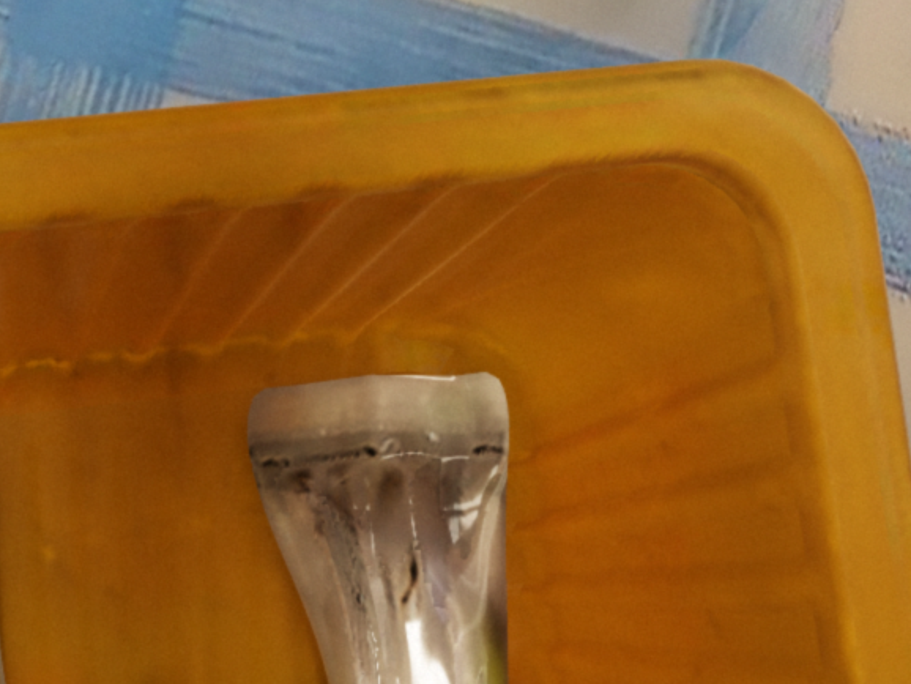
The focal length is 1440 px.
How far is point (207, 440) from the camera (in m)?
0.234
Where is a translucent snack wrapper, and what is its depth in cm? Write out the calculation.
Pixel: (402, 577)
Edge pixels: (283, 558), (505, 557)
Apparent size = √((505 − 283)² + (558 − 557)²) = 222 px
Physical size ≈ 3.4 cm
Depth = focal length × physical size / apparent size = 1440 × 3.4 / 222 = 22.1 cm
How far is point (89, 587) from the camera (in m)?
0.229
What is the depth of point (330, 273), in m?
0.209
